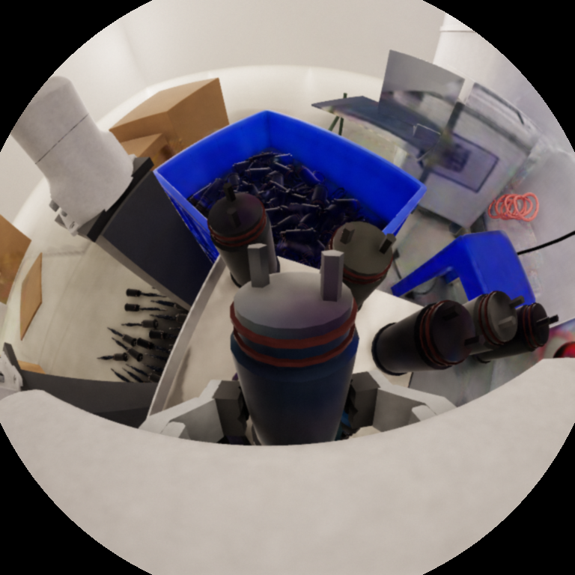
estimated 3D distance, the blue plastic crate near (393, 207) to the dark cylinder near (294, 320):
60.7 centimeters
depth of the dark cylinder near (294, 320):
4.9 centimeters
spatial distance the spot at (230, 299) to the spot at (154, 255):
28.8 centimeters
